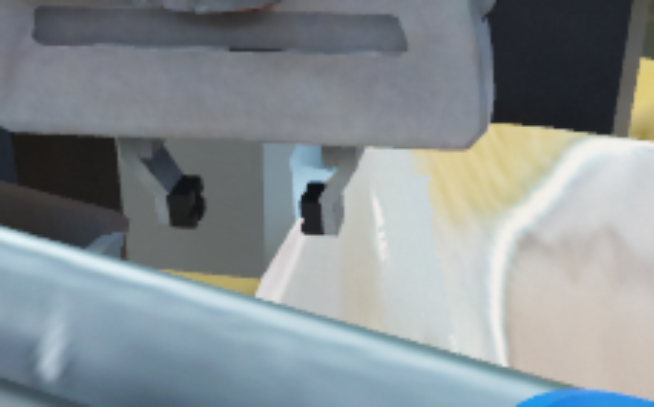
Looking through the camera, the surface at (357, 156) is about 41.7 cm away.
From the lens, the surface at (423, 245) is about 61.1 cm away.
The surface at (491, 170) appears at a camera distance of 59.7 cm.
